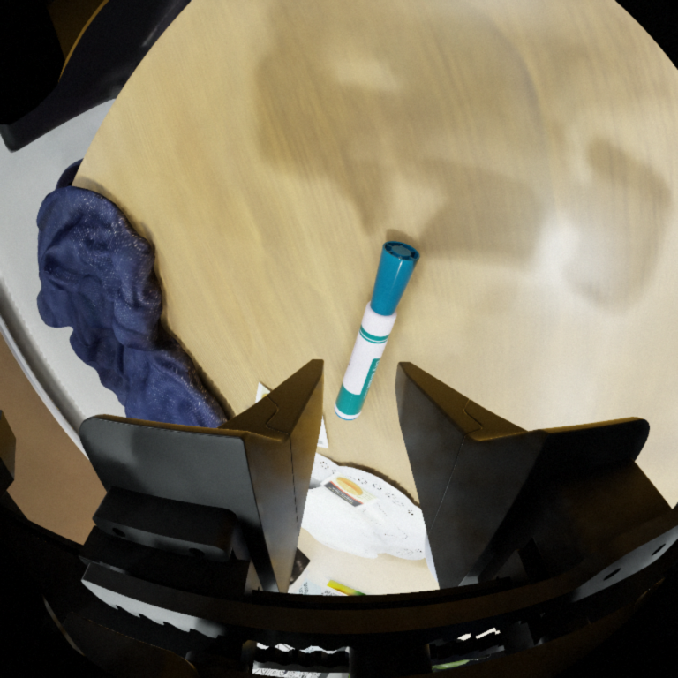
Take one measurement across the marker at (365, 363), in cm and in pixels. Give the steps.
Real size ≈ 1.7 cm
Edges: (350, 358), (377, 367)
Size in pixels = √((377 − 350)² + (367 − 358)²) = 28 px
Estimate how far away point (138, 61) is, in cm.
40.2
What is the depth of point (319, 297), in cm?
20.2
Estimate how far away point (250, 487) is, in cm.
4.1
